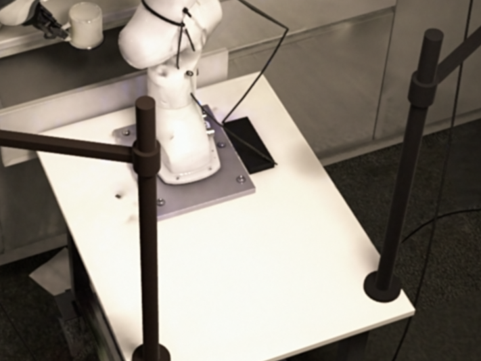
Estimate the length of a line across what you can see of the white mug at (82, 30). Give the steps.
Physical size: about 11.6 cm
Edges: (82, 2), (82, 50)
Apparent size = 50 - 2 = 48 px
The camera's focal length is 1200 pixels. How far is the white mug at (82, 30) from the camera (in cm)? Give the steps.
Depth = focal length * physical size / apparent size = 1200 * 11.6 / 48 = 290.0 cm
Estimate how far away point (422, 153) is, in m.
3.857
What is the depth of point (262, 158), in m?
2.794
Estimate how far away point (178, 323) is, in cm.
250.8
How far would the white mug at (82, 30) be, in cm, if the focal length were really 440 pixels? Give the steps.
Depth = focal length * physical size / apparent size = 440 * 11.6 / 48 = 106.3 cm
